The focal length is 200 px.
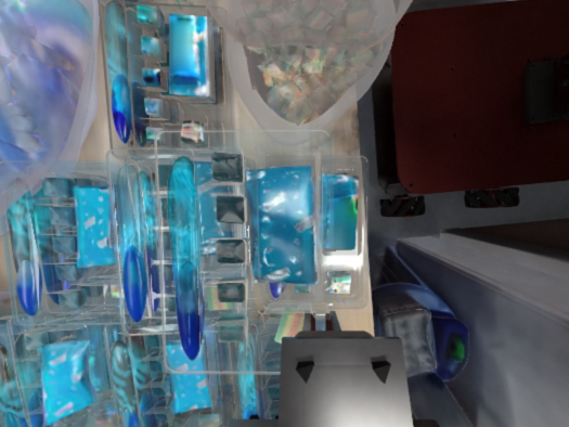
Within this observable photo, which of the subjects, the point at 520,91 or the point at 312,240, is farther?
the point at 520,91

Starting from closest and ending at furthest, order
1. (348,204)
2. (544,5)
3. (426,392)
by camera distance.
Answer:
(348,204), (426,392), (544,5)

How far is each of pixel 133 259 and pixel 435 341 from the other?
0.593 m

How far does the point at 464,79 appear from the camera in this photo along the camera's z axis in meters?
0.534

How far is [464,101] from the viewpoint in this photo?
0.539m

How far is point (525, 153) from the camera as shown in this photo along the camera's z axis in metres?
0.525

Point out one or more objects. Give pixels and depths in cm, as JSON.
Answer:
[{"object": "blue packet", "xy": [282, 215], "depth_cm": 13.0}, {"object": "clear tray", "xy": [83, 295], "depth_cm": 22.3}]

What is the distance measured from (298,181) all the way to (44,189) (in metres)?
0.243

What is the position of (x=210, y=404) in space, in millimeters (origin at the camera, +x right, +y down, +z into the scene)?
(-69, 192, 217)

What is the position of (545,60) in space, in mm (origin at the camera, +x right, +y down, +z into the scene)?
(771, -451, 487)

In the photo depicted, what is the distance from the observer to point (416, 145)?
0.570 m

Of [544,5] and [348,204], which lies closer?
[348,204]

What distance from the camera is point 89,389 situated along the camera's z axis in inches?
9.02

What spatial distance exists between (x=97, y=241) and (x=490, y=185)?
89.2 centimetres

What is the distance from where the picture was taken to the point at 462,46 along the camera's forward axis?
52.7cm

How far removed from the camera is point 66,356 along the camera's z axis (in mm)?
227

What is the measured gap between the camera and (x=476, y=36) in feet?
1.704

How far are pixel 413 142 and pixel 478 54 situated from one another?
1.029ft
